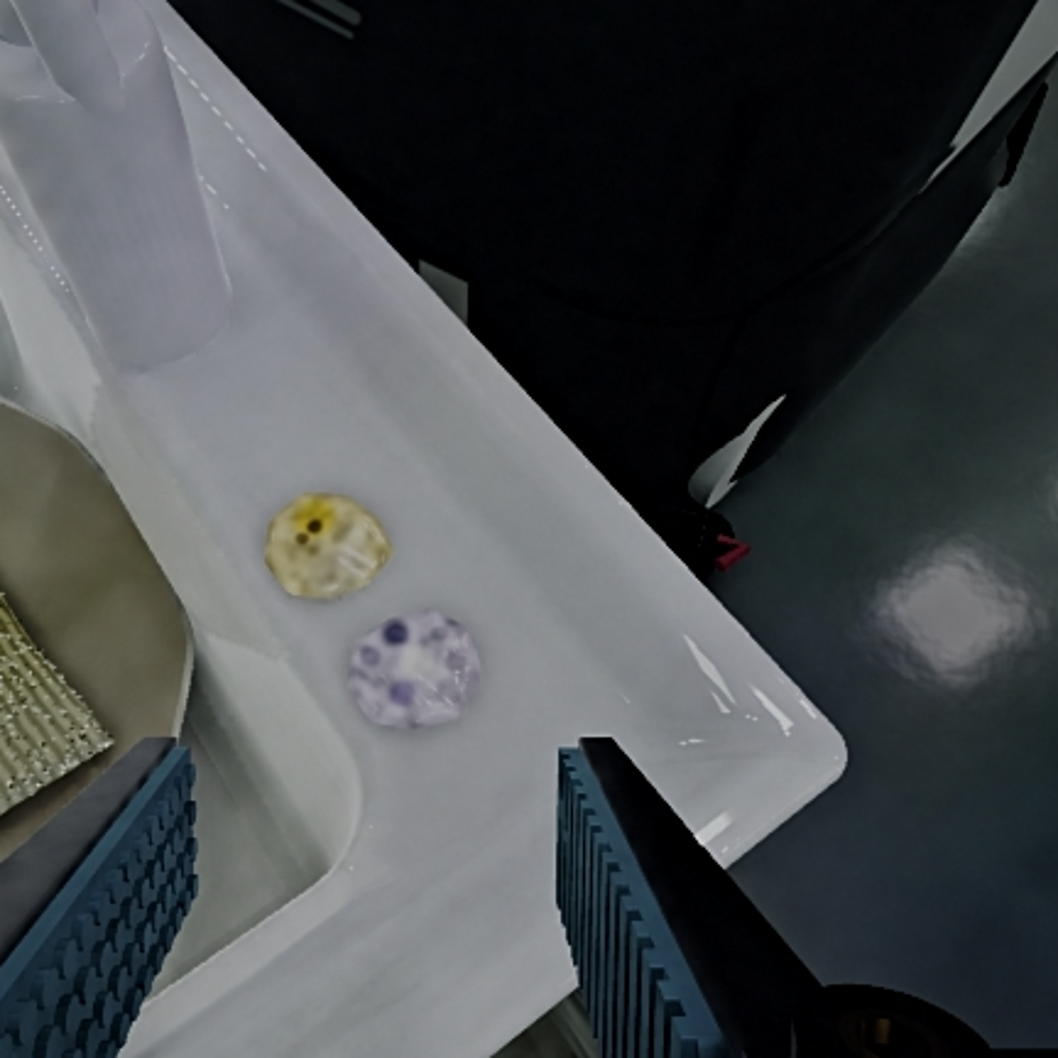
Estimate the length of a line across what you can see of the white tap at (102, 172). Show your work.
True size ≈ 5.0 cm
Opposite edges: (27, 198), (190, 143)
Apparent size = √((190 − 27)² + (198 − 143)²) = 172 px
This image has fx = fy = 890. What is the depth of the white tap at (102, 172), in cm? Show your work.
Depth = focal length × true size / apparent size = 890 × 5.0 / 172 = 25.9 cm
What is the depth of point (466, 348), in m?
0.292
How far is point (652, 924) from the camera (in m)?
0.077
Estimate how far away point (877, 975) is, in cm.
65.3
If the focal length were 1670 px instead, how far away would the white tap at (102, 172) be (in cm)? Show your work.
Depth = focal length × true size / apparent size = 1670 × 5.0 / 172 = 48.5 cm
